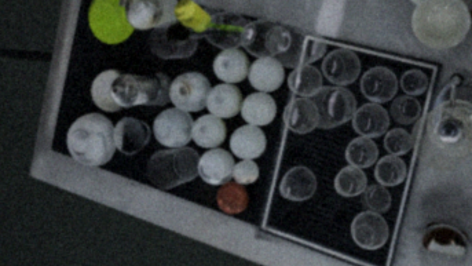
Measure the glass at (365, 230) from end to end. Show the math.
Actual size ≈ 7.5 cm
Endpoints: (350, 230), (388, 230)
Size in pixels = 388 - 350 = 38 px
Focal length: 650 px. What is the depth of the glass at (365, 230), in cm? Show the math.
Distance = focal length · actual size / size in pixels = 650 · 7.5 / 38 = 128.3 cm
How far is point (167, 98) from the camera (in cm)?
151.4
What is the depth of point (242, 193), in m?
1.42
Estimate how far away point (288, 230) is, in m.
1.42
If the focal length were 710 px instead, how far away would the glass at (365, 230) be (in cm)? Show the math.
Distance = focal length · actual size / size in pixels = 710 · 7.5 / 38 = 140.1 cm
